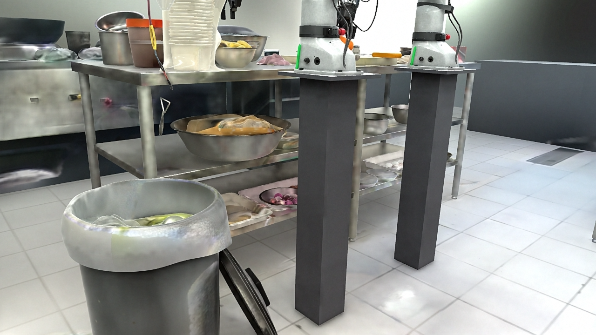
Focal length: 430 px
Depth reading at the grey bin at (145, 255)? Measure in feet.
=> around 3.1 ft
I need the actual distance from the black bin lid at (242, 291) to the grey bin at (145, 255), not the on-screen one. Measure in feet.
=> around 1.1 ft
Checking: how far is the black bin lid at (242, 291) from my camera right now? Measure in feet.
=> around 3.8 ft
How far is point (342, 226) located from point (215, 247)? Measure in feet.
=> around 1.8 ft
